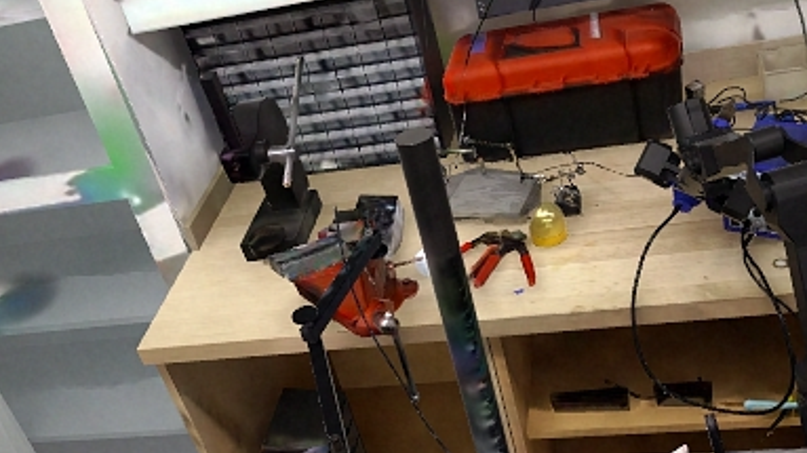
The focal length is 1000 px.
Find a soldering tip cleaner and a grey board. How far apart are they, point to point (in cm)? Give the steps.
Soldering tip cleaner: at (550, 218), depth ≈ 178.3 cm
Grey board: at (494, 201), depth ≈ 191.6 cm
Offset across the image ≈ 9.2 cm
Depth offset = 191.6 − 178.3 = 13.3 cm
Distance = √(offset across the image² + depth offset²) = √(9.2² + 13.3²) = 16.2 cm
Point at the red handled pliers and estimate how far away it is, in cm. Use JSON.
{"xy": [506, 237], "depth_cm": 184.8}
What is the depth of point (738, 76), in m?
2.150
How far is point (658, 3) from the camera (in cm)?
205.4
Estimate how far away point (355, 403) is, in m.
2.822
